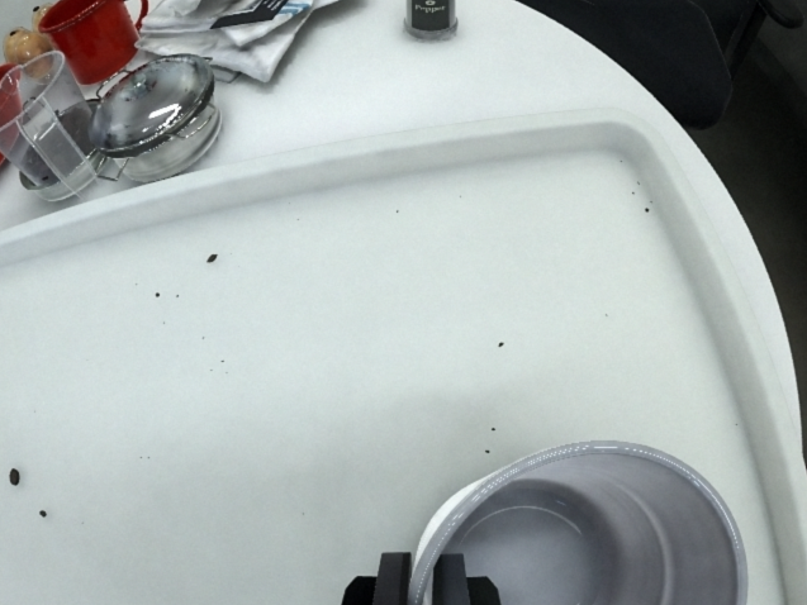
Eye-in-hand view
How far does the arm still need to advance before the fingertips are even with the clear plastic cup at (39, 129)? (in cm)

about 11.6 centimetres

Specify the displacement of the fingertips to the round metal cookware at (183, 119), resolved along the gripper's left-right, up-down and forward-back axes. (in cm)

left: 15.3 centimetres; up: 16.9 centimetres; forward: 16.4 centimetres

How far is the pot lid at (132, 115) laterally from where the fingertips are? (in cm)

left: 18.3 centimetres

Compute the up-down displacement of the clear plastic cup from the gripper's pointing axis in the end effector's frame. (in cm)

up: 16.2 centimetres

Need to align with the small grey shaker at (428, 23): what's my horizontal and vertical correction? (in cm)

right: 0.4 centimetres; up: 26.5 centimetres

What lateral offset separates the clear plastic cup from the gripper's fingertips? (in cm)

left: 23.8 centimetres

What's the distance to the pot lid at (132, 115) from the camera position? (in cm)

about 24.0 centimetres

